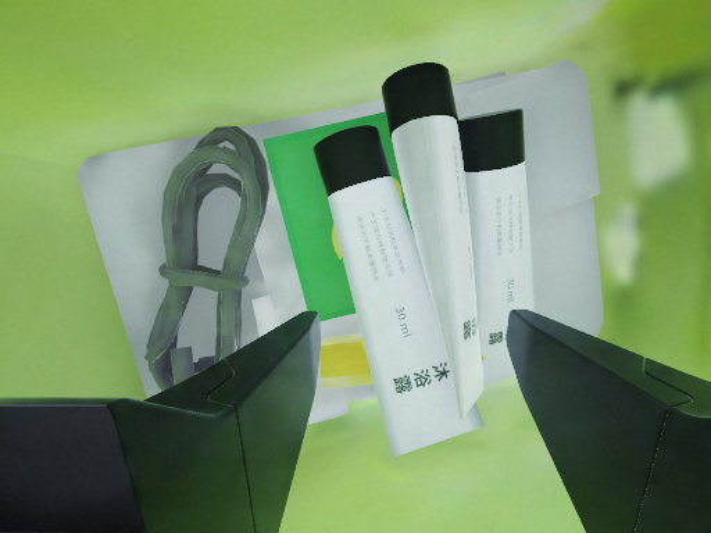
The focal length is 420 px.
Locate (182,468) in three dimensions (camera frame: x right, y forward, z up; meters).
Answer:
(-0.019, 0.046, -0.022)

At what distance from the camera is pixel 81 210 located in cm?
17.0

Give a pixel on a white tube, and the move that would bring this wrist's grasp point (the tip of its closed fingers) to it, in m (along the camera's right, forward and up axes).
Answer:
(443,179), offset (0.013, 0.025, 0.045)

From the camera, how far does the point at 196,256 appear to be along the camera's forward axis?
17.0cm

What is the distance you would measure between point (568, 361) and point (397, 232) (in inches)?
2.92

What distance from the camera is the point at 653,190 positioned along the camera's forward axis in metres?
0.15

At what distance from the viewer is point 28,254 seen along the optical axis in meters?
0.14

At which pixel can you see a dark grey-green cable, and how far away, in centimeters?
[182, 204], 15.7 centimeters

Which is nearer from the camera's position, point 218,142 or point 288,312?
point 218,142

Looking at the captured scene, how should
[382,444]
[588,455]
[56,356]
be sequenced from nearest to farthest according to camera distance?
1. [588,455]
2. [56,356]
3. [382,444]

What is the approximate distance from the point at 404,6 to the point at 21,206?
0.14m

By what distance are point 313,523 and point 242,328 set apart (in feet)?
0.27

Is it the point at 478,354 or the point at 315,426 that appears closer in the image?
the point at 478,354

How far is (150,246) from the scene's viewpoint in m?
0.17

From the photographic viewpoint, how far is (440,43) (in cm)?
13.6

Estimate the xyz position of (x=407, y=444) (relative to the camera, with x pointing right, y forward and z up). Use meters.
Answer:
(0.019, 0.151, -0.065)

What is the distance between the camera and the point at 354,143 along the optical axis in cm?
13.6

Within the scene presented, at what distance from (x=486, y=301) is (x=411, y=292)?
42 millimetres

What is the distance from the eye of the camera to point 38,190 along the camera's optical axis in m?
0.15
